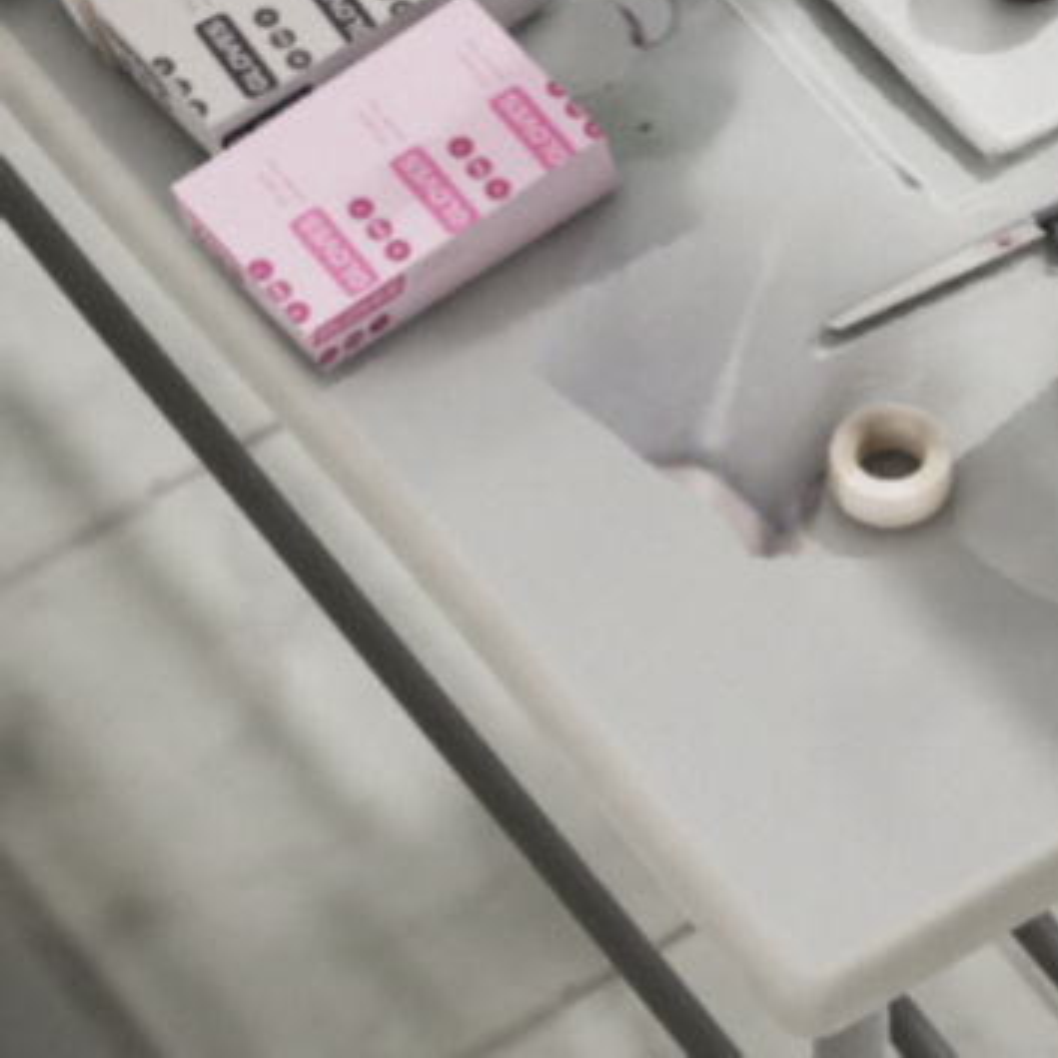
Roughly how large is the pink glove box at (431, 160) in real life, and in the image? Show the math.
Real size ≈ 19.5 cm
Edge pixels: (243, 285), (552, 81)
Size in pixels = √((552 - 243)² + (285 - 81)²) = 370 px
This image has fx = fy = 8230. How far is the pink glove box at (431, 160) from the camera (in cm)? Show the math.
Depth = focal length × real size / size in pixels = 8230 × 19.5 / 370 = 433.7 cm
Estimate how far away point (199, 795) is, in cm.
517.5
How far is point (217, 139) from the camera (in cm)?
426.1
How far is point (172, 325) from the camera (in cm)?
540.8
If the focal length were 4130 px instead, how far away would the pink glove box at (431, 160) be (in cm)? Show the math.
Depth = focal length × real size / size in pixels = 4130 × 19.5 / 370 = 217.7 cm
